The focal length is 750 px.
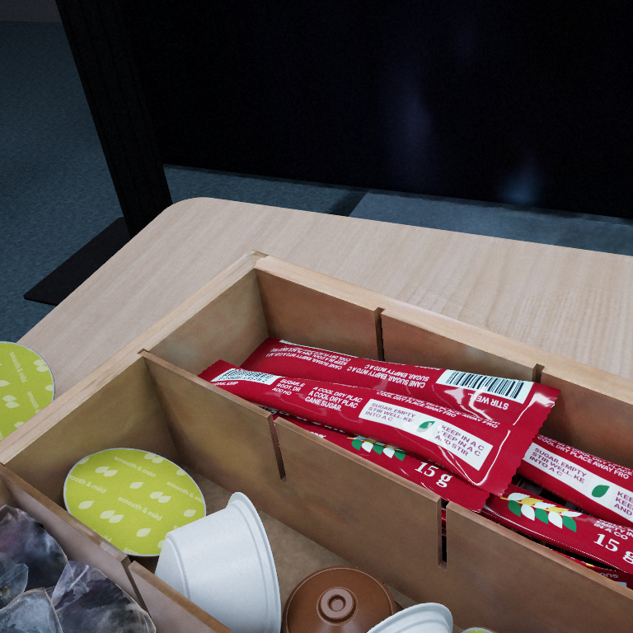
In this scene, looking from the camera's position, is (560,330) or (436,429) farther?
(560,330)

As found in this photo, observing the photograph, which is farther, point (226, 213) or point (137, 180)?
point (137, 180)

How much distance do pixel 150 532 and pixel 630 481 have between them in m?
0.171

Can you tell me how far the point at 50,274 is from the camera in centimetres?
174.0

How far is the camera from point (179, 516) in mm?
286

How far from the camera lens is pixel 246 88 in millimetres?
1837

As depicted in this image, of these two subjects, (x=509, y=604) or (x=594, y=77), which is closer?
(x=509, y=604)

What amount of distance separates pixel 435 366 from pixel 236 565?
0.373 ft

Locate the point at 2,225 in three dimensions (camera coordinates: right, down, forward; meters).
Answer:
(-0.832, -0.242, 1.976)

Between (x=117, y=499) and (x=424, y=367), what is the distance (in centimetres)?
12.8

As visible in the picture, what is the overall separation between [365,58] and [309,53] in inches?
5.23

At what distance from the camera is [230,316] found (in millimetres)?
339

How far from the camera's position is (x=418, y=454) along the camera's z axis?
0.261 meters

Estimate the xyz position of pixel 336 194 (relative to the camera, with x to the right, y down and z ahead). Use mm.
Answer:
(52, -312, 1900)

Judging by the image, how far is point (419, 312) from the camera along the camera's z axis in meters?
0.303

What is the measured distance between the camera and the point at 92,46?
4.545 ft

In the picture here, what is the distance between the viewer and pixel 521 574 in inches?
8.80
